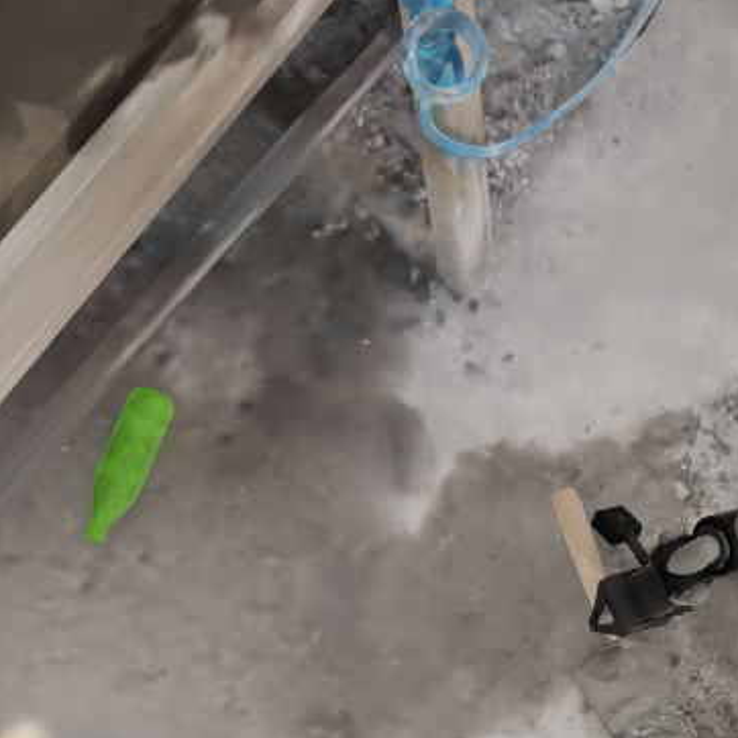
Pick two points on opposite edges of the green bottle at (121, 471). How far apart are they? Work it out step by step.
Actual span ≈ 22.4 cm
Edge pixels: (92, 541), (156, 390)
Span in pixels = sqrt((156 - 92)^2 + (541 - 390)^2) = 164 px
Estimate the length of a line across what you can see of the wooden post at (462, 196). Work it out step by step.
Actual span ≈ 7.8 cm
Edge pixels: (428, 201), (489, 193)
Span in pixels = sqrt((489 - 428)^2 + (201 - 193)^2) = 62 px
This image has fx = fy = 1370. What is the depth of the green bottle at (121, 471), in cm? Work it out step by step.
Depth = focal length * actual span / span in pixels = 1370 * 22.4 / 164 = 187.1 cm
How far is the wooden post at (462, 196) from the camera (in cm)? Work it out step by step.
Depth = focal length * actual span / span in pixels = 1370 * 7.8 / 62 = 172.4 cm
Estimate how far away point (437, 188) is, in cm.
165.9
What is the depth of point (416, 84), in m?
1.225
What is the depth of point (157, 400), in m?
1.857
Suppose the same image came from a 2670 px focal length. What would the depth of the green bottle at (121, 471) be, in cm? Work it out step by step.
Depth = focal length * actual span / span in pixels = 2670 * 22.4 / 164 = 364.7 cm
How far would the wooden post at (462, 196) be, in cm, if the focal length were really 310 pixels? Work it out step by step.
Depth = focal length * actual span / span in pixels = 310 * 7.8 / 62 = 39.0 cm
